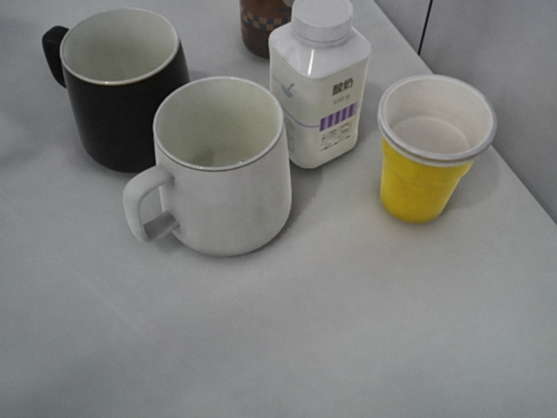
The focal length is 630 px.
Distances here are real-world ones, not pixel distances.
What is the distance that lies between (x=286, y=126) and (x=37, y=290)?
209mm

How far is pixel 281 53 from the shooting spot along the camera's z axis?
0.421 metres

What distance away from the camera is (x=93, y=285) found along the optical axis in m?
0.423

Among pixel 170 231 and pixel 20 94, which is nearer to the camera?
pixel 170 231

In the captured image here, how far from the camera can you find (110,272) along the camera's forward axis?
429 mm

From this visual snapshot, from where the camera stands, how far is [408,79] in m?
0.418

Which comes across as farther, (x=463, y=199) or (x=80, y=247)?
(x=463, y=199)

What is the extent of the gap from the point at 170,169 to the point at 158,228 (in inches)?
2.04

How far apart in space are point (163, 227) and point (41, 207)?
0.108 m

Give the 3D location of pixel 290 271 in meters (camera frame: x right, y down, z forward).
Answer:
(0.008, 0.043, 0.431)

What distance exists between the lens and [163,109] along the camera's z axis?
1.320 feet

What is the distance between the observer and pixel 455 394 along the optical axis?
38.2cm

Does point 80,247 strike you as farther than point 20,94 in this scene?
No

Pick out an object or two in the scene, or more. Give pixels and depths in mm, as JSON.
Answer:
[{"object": "yellow cup", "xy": [454, 118], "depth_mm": 434}, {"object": "white mug", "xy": [224, 133], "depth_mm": 463}, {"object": "white bottle", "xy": [331, 92], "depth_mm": 426}]

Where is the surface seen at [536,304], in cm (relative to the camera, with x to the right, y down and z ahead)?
(17.3, 6.4, 41.9)

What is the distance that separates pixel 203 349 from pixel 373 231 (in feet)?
0.486

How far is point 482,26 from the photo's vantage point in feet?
1.575

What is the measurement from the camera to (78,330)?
1.324ft
